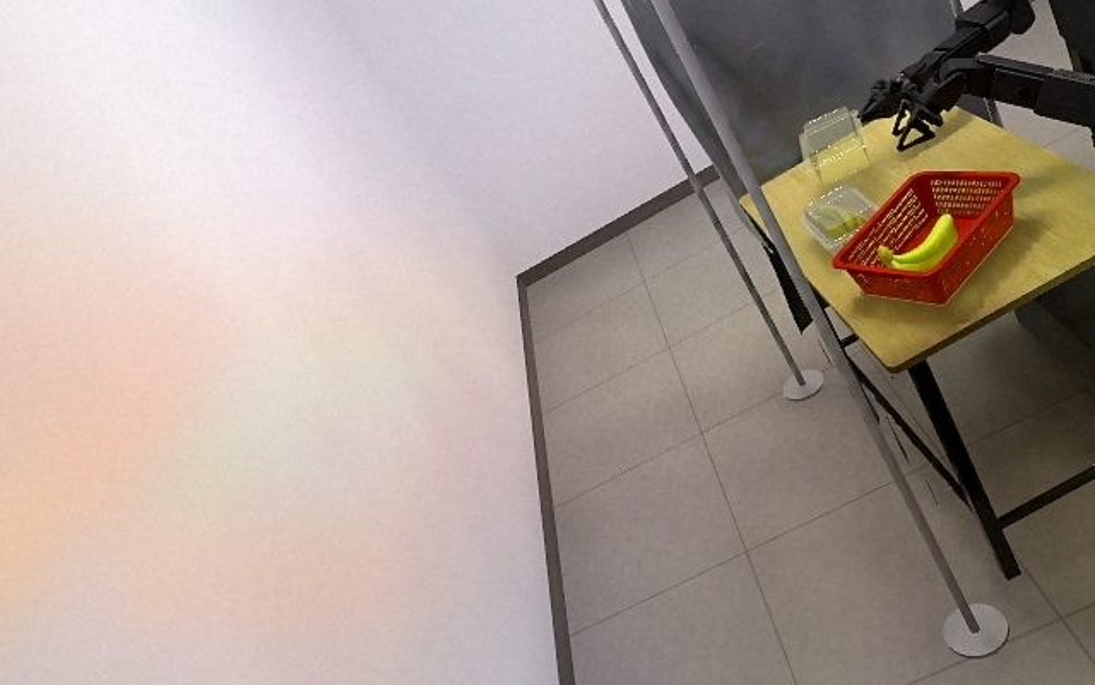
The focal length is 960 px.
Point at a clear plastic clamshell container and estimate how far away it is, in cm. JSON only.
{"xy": [844, 142], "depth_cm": 232.5}
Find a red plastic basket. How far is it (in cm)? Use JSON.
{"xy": [947, 283], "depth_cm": 191.5}
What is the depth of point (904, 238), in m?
2.151
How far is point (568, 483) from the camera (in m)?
3.442
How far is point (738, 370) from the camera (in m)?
3.429
